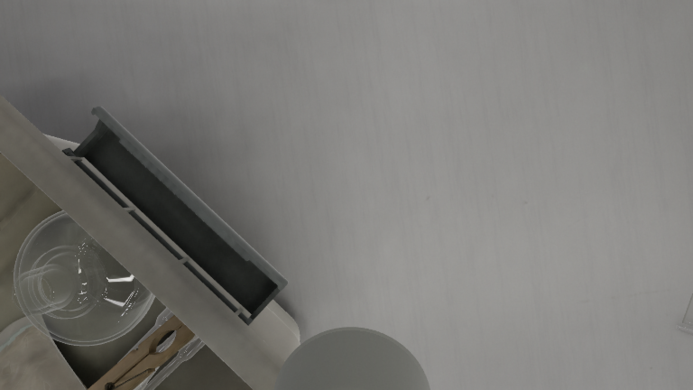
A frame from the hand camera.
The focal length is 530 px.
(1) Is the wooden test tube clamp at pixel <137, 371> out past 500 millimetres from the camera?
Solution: No.
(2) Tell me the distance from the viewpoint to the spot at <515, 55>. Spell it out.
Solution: Three hundred thirty-two millimetres.
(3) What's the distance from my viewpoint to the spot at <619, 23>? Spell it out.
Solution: Three hundred twenty-nine millimetres.
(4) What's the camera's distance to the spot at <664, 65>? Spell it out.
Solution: Three hundred twenty-eight millimetres.
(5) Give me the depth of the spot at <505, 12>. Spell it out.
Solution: Three hundred thirty-two millimetres.
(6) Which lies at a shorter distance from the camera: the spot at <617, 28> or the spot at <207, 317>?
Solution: The spot at <207, 317>.
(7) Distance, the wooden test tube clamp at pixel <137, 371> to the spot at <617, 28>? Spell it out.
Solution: Three hundred fifty-five millimetres.
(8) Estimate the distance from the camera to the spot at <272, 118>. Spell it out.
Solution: Three hundred forty millimetres.
